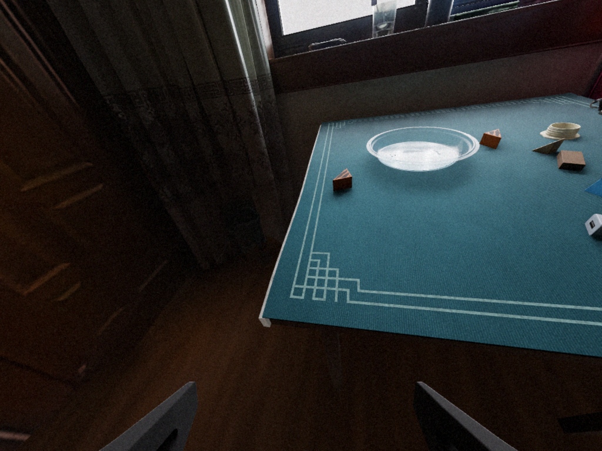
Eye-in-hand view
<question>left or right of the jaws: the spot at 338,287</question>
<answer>Right.</answer>
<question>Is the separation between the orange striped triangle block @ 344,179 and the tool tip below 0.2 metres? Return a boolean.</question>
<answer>False</answer>
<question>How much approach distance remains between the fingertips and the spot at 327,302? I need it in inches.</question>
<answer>6.1 inches.</answer>
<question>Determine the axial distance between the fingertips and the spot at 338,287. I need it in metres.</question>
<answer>0.169 metres.</answer>
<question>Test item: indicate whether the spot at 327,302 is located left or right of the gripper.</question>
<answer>Right.</answer>
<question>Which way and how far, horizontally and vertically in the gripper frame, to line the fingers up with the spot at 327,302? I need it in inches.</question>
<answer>1.2 inches to the right; 1.8 inches down.</answer>
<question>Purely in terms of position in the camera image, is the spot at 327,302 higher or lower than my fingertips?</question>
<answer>Higher.</answer>
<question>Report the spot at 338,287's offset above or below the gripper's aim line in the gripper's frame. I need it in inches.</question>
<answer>1.3 inches down.</answer>
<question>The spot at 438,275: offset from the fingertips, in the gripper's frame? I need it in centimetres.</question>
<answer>17.4 centimetres to the right; 1.3 centimetres down; 16.4 centimetres forward.</answer>
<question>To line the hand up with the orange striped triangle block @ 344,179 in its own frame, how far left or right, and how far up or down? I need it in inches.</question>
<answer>3.6 inches to the right; 4.7 inches up.</answer>
